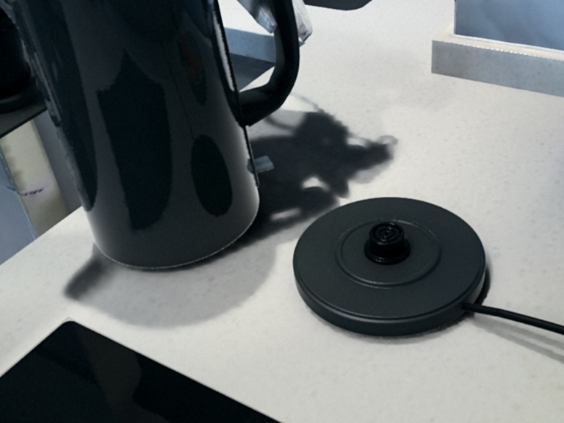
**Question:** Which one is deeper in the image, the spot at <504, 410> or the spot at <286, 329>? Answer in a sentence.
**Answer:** It would be the spot at <286, 329>.

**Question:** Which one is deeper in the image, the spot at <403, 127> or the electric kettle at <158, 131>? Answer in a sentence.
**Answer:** It would be the spot at <403, 127>.

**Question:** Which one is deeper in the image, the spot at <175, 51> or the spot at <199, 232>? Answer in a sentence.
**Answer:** It would be the spot at <199, 232>.

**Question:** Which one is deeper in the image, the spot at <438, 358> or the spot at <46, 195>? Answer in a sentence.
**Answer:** It would be the spot at <46, 195>.

